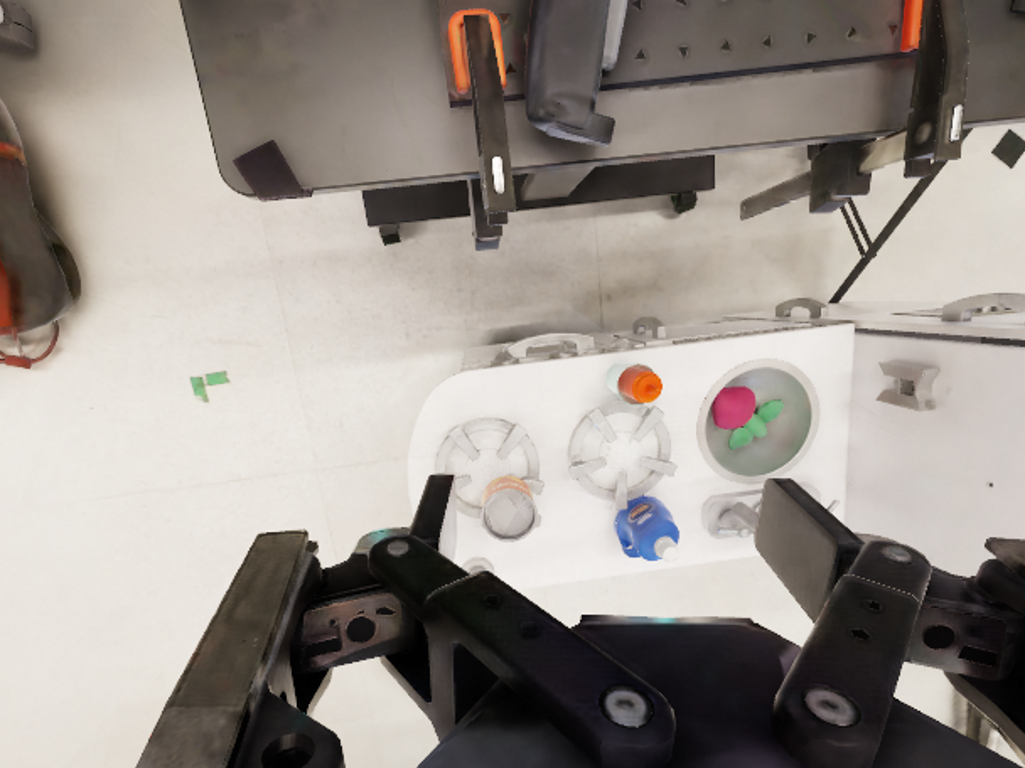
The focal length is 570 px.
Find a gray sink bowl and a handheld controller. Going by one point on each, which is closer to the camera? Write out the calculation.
Gray sink bowl: at (794, 428), depth ~ 76.8 cm
Handheld controller: at (574, 5), depth ~ 29.2 cm
Comparison: 29.2 < 76.8
Answer: handheld controller
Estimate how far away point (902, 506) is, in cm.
67.4
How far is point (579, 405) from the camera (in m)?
0.71
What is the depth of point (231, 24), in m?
0.32
